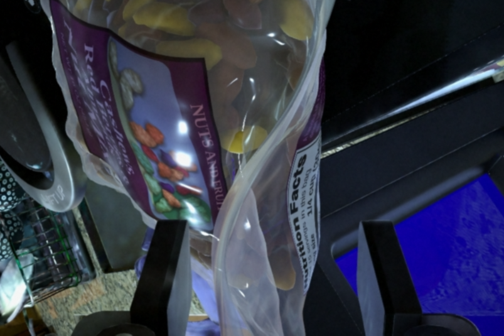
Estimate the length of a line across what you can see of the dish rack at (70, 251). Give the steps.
Real size ≈ 13.1 cm
Edge pixels: (8, 240), (75, 220)
Apparent size = √((75 − 8)² + (240 − 220)²) = 70 px
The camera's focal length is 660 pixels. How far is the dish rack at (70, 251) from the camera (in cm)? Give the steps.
Distance = focal length × real size ÷ apparent size = 660 × 13.1 ÷ 70 = 123.5 cm
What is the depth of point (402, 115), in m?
0.410
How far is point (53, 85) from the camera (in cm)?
42.1
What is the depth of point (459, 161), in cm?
40.3
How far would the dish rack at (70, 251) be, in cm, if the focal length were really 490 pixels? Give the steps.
Distance = focal length × real size ÷ apparent size = 490 × 13.1 ÷ 70 = 91.7 cm
